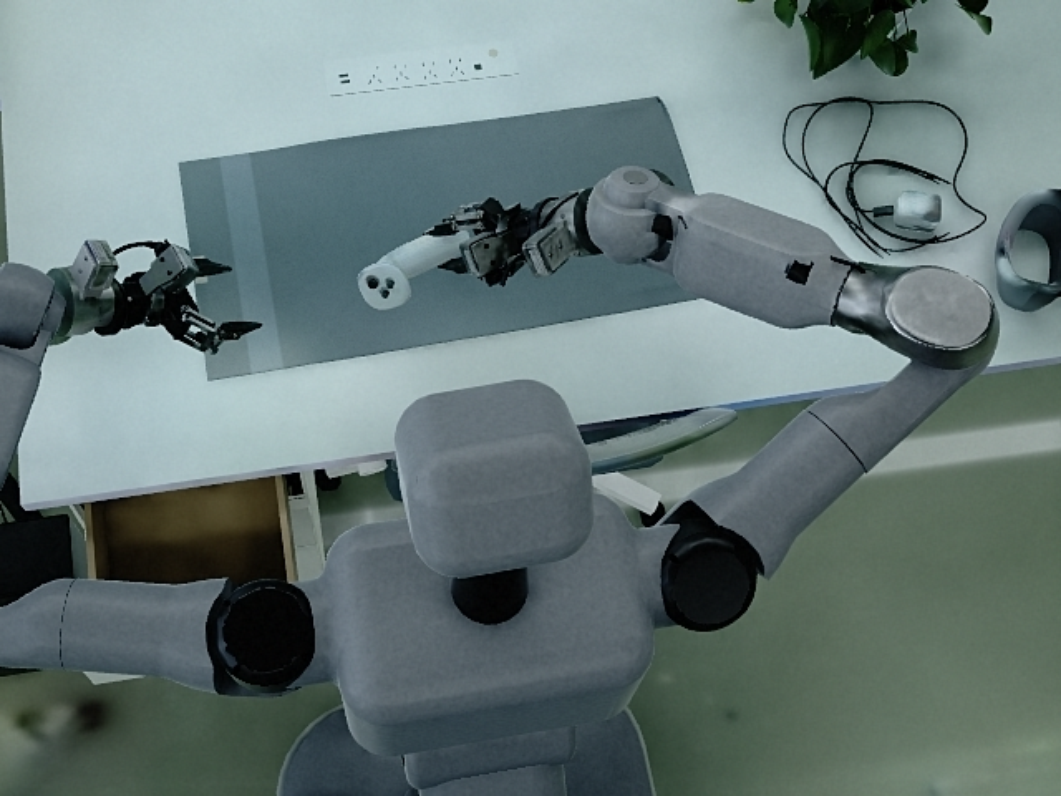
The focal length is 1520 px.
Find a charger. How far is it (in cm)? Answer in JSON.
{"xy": [927, 206], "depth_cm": 216.5}
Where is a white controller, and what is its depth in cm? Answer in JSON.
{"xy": [382, 294], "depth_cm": 183.0}
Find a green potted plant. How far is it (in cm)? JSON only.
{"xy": [831, 45], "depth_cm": 215.0}
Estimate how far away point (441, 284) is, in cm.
211.7
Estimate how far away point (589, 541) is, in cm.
145.7
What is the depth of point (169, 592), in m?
1.447
